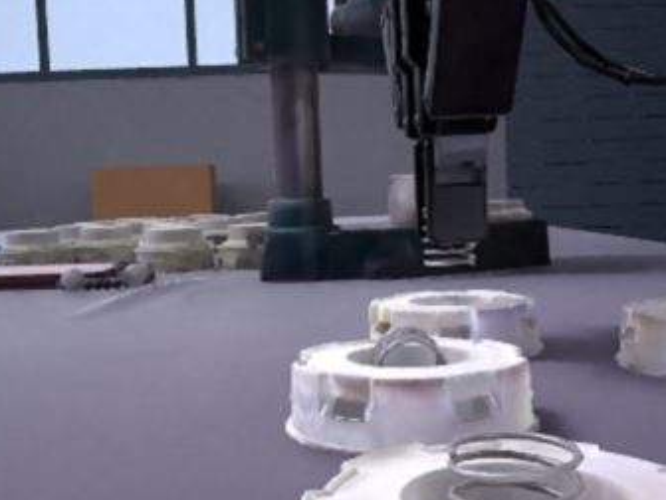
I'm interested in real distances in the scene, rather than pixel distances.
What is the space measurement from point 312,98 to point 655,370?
368 mm

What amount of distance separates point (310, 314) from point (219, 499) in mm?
269

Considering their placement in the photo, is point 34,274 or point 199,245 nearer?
point 34,274

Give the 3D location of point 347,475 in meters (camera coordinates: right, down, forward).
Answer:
(0.002, 0.036, 0.146)

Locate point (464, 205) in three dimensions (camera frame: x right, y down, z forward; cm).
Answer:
(4.7, -1.6, 33.3)

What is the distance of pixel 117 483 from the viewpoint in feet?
0.67

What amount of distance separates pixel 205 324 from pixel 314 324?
0.174 ft

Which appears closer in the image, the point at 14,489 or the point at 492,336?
the point at 14,489

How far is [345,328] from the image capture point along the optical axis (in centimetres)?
41.1

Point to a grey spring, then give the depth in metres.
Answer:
[550, 439], 0.139 metres

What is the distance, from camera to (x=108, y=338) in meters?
0.41

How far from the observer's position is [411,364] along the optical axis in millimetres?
259

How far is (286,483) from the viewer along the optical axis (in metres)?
0.20

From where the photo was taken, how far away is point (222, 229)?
91.4 cm

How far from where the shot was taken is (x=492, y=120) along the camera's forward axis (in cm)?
32.6

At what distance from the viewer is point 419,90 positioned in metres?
0.33

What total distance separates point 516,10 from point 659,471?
0.579 feet

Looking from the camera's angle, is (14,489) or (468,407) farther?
(468,407)
